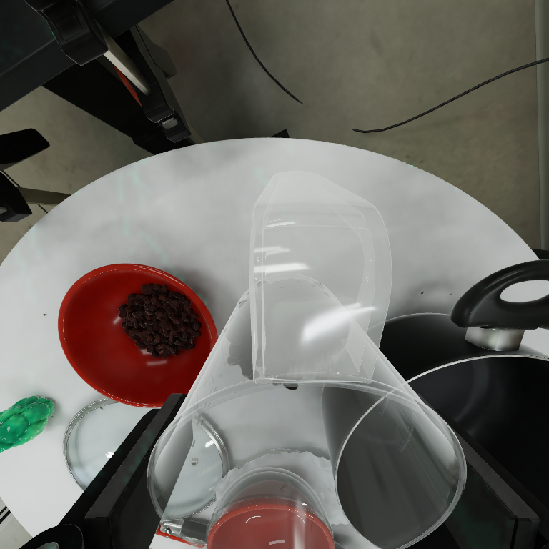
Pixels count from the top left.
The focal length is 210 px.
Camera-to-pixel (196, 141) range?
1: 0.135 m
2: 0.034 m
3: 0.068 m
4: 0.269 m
4
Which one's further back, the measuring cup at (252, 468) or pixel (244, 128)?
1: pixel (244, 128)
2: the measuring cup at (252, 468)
1
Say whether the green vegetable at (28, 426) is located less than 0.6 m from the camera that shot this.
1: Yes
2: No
1
